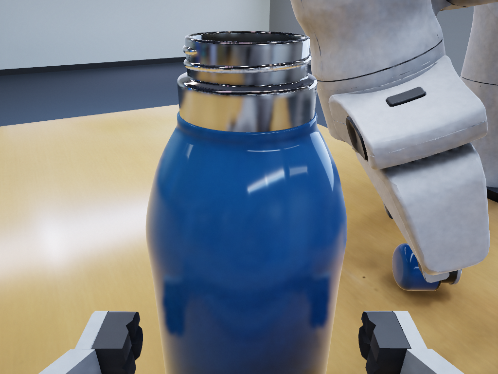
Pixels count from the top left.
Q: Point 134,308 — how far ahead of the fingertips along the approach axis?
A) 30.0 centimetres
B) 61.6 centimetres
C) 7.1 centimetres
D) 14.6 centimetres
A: D
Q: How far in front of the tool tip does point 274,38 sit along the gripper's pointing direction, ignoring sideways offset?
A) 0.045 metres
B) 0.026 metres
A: B
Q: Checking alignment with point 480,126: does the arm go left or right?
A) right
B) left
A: A
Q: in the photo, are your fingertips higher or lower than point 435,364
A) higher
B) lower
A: A
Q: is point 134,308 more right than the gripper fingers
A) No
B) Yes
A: A
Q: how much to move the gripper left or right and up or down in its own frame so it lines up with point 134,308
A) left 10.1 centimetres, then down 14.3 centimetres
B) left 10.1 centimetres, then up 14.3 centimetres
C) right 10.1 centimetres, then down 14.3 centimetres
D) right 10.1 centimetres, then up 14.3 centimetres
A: A
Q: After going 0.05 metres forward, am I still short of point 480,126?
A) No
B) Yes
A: B
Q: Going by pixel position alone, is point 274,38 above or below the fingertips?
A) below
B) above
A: B
